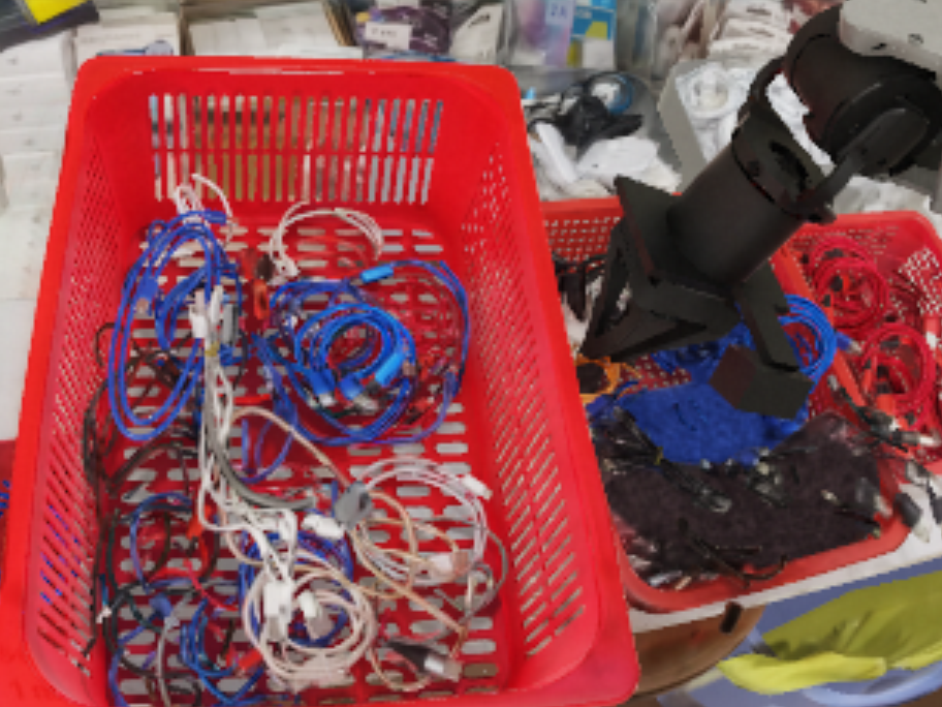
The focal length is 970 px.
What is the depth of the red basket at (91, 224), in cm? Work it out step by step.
True size ≈ 28.0 cm
Edges: (22, 401), (581, 401)
Size in pixels = 581 − 22 = 559 px
Depth = focal length × true size / size in pixels = 970 × 28.0 / 559 = 48.6 cm
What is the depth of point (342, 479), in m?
0.558
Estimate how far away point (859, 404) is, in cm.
59.4
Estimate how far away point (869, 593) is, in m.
1.026
